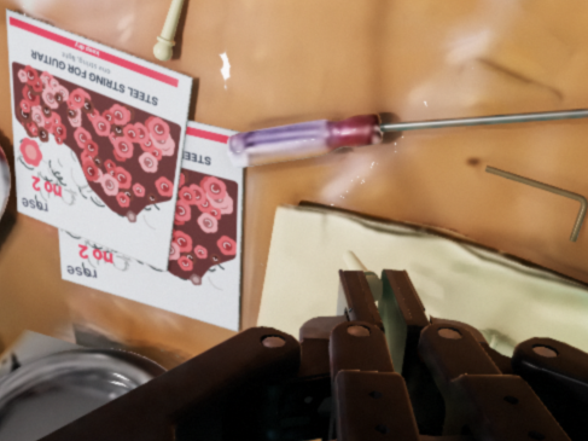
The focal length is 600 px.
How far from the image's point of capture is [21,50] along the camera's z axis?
0.269 m

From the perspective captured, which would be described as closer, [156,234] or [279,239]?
[279,239]

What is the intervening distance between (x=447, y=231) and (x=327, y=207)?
4.8 centimetres

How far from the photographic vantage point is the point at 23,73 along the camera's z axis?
272mm

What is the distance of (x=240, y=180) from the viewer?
254 mm

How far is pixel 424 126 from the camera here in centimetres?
21.8

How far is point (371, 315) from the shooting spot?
142mm

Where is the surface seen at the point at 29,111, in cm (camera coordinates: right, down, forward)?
(-12.1, -5.0, 27.7)

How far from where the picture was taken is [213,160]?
25.5 centimetres

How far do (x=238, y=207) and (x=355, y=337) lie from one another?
5.60 inches

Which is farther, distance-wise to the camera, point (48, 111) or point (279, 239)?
point (48, 111)

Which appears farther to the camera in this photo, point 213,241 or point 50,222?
point 50,222

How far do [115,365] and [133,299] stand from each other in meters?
0.035

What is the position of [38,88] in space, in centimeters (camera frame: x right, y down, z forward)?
(-11.5, -5.9, 27.2)

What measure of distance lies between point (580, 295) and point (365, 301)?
0.355ft

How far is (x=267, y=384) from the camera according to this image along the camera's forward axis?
117 millimetres

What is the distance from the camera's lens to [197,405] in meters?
0.099
